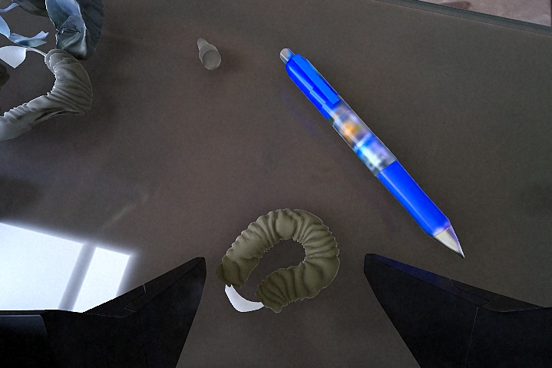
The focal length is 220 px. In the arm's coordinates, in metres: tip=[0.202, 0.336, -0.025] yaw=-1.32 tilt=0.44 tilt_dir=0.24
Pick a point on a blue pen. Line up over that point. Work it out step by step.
Blue pen: at (385, 171)
Going straight down, the gripper lands at: (282, 264)
Error right in the image ≈ 0.055 m
Error up in the image ≈ 0.047 m
Image right, in the arm's axes = (cos(yaw), sin(yaw)) = (cos(-1.32), sin(-1.32)) = (0.248, -0.969)
Image up, in the arm's axes = (-sin(yaw), cos(yaw)) = (0.969, 0.248)
Move = error right · image right + error up · image up = 0.055 · (0.248, -0.969) + 0.047 · (0.969, 0.248) = (0.059, -0.042) m
New position = tip + move = (0.202, 0.336) + (0.059, -0.042) = (0.261, 0.294) m
Distance to move = √(0.059² + (-0.042)²) = 0.072 m
Lined up before the move (within 0.02 m)? 0.072 ≥ 0.02, so no
